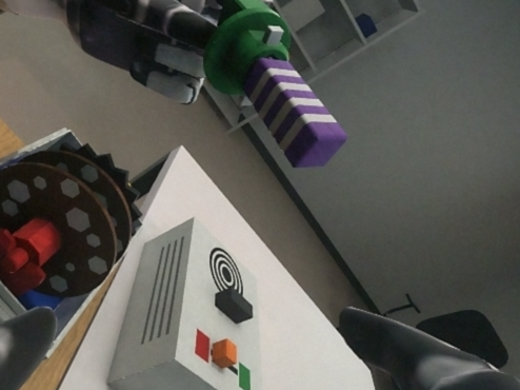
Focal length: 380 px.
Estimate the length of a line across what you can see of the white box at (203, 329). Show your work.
Real size ≈ 15.4 cm
Edges: (126, 308), (259, 345)
Size in pixels = √((259 − 126)² + (345 − 308)²) = 138 px
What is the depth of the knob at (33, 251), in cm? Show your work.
Real size ≈ 2.8 cm
Edges: (14, 232), (44, 262)
Size in pixels = √((44 − 14)² + (262 − 232)²) = 42 px
Distance from the camera = focal length × real size / size in pixels = 380 × 2.8 / 42 = 25.3 cm
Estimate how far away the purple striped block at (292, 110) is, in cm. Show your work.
Real size ≈ 2.3 cm
Edges: (268, 130), (313, 93)
Size in pixels = √((313 − 268)² + (130 − 93)²) = 58 px
Distance from the camera = focal length × real size / size in pixels = 380 × 2.3 / 58 = 15.1 cm
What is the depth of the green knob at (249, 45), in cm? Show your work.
Real size ≈ 4.3 cm
Edges: (231, 94), (266, 4)
Size in pixels = √((266 − 231)² + (94 − 4)²) = 97 px
Distance from the camera = focal length × real size / size in pixels = 380 × 4.3 / 97 = 16.8 cm
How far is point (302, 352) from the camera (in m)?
0.708
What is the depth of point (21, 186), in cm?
26.5
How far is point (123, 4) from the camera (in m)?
0.176
